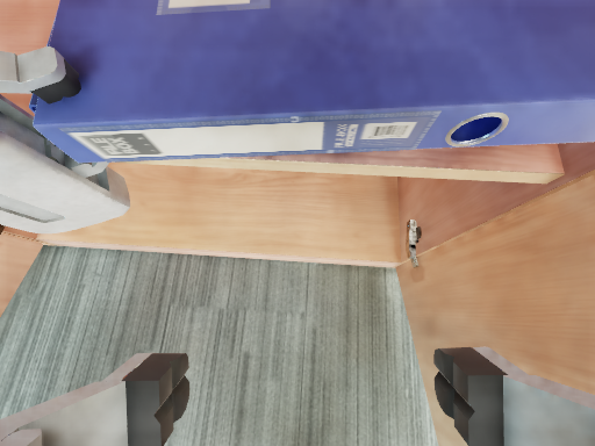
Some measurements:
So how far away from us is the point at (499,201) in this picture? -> 0.300 m.
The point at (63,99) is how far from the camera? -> 0.141 m.
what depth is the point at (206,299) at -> 0.670 m.
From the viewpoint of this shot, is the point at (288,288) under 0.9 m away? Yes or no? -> Yes.
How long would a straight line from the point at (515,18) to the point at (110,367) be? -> 0.853 m.
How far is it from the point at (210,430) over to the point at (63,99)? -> 0.681 m.
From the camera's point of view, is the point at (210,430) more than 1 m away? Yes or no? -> No.
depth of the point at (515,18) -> 0.143 m.
